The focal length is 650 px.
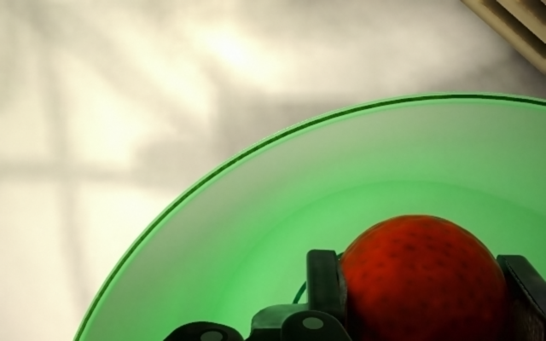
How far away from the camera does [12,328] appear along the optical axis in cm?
20.6

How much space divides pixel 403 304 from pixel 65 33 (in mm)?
129

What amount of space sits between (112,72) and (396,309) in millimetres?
113

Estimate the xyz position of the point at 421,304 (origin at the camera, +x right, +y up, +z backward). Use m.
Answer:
(0.031, -0.028, -0.134)

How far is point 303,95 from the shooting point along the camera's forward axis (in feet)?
0.641

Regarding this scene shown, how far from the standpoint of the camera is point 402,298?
0.133 metres

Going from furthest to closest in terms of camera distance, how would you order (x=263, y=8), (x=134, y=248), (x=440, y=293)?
(x=263, y=8), (x=440, y=293), (x=134, y=248)

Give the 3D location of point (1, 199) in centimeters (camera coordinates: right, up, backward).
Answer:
(-8.4, -0.9, -20.1)

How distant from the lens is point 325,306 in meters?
0.132

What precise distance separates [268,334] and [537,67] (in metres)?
0.120

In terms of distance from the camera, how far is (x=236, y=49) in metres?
0.194

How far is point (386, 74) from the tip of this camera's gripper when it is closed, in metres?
0.064

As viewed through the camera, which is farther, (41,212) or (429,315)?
(41,212)

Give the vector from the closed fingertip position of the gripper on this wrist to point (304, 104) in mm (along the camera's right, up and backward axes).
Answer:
(-26, 50, -28)

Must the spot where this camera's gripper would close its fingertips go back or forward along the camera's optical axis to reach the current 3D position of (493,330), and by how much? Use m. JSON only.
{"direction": "back", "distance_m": 0.027}

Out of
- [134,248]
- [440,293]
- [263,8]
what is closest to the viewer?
[134,248]

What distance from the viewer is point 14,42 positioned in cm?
19.5

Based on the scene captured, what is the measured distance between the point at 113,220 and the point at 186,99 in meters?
0.044

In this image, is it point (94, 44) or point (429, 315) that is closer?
point (429, 315)

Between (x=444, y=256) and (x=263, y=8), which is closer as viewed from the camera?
(x=444, y=256)

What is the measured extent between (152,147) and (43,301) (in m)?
0.060

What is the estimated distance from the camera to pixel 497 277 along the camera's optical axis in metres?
0.146

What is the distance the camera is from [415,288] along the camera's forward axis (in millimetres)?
135

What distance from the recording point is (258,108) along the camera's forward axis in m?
0.196

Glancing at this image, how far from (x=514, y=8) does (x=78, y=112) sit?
5.01 inches

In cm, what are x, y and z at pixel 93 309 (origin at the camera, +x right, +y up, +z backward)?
(-3.2, -2.5, -11.6)

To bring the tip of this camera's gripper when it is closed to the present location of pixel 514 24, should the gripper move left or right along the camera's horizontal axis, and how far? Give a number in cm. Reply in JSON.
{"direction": "right", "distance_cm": 3.2}
